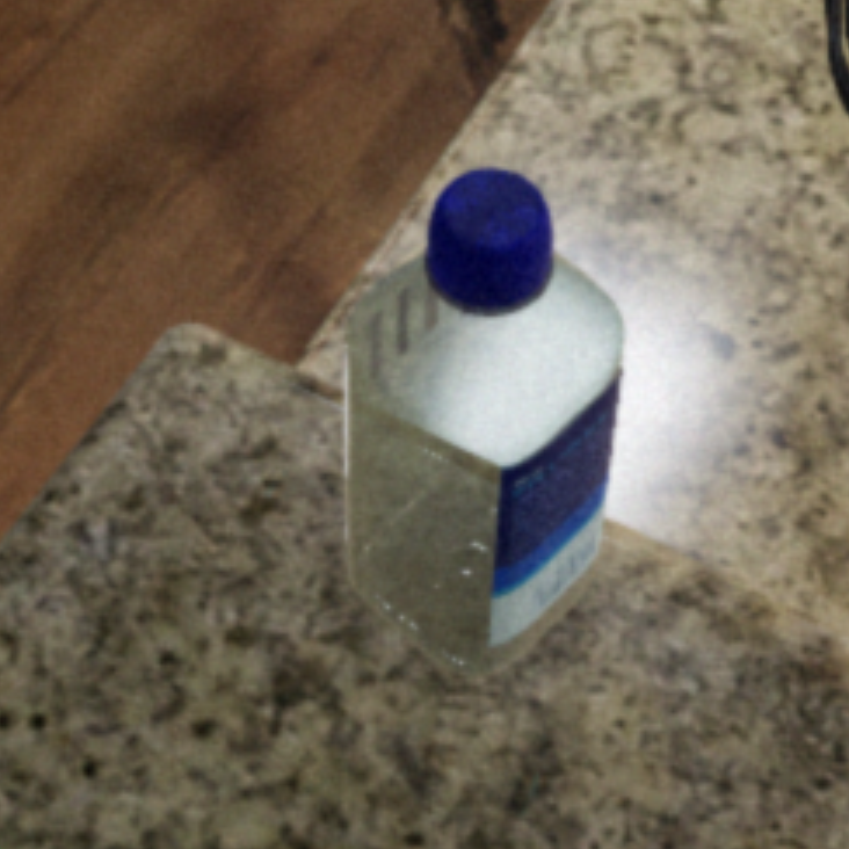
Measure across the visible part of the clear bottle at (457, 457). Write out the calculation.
Real span ≈ 7.2 cm
Edges: (344, 445), (608, 473)
Span in pixels = √((608 − 344)² + (473 − 445)²) = 265 px
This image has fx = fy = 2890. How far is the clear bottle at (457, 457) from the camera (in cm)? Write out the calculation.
Distance = focal length × real span / span in pixels = 2890 × 7.2 / 265 = 78.5 cm
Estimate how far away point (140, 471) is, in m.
0.879
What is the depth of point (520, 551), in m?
0.772
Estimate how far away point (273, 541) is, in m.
0.862
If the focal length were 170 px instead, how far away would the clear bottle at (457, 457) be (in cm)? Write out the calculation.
Distance = focal length × real span / span in pixels = 170 × 7.2 / 265 = 4.6 cm
